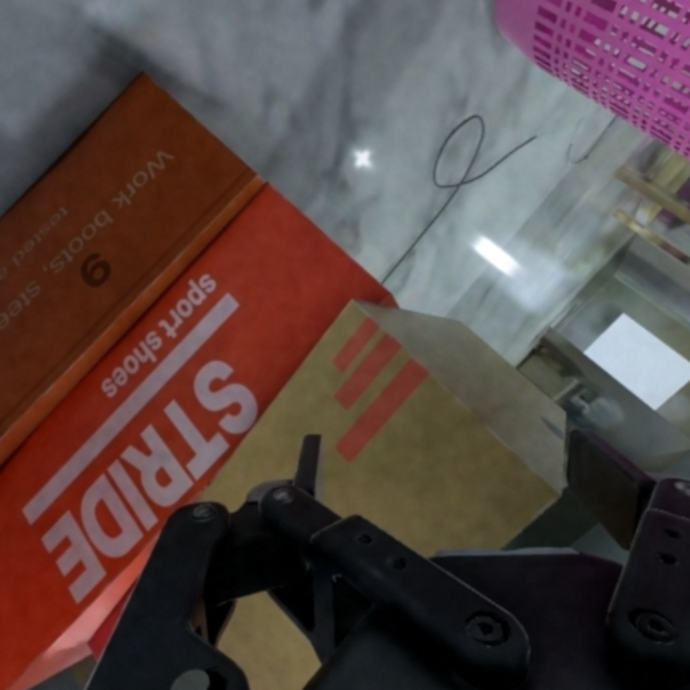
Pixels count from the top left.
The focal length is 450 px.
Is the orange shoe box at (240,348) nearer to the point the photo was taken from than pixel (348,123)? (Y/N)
Y
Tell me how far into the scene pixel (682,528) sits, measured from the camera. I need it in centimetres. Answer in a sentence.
Pixel (682,528) appears at a camera distance of 8.7cm.
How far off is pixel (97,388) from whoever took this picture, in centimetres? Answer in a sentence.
Pixel (97,388) is at a depth of 27.2cm.
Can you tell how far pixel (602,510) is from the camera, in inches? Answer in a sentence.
Relative to the camera, pixel (602,510) sits at a depth of 5.2in.
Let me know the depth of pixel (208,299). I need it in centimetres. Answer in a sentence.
The depth of pixel (208,299) is 26.3cm.
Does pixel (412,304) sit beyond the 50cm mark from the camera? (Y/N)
Y
